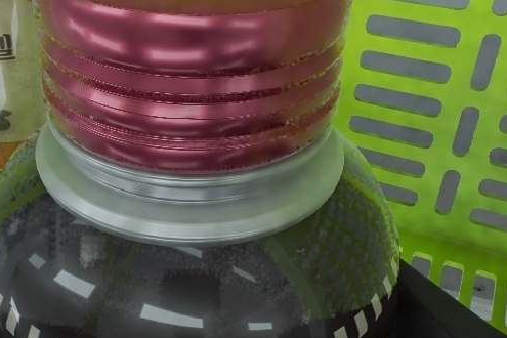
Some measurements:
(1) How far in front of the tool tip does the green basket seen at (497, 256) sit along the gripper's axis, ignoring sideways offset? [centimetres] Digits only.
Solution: 8.8
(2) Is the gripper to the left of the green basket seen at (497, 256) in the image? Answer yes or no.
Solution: yes
